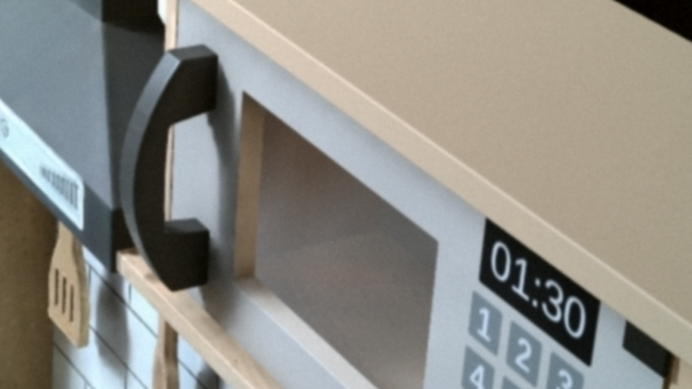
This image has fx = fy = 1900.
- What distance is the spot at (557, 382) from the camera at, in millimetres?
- approximately 529 mm
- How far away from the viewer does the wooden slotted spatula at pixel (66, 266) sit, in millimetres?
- approximately 1023 mm
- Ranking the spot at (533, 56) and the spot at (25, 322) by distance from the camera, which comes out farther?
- the spot at (25, 322)
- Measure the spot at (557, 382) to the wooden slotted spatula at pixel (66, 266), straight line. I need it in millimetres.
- approximately 537 mm
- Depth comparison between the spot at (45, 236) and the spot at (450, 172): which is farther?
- the spot at (45, 236)
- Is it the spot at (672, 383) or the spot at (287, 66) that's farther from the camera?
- the spot at (287, 66)
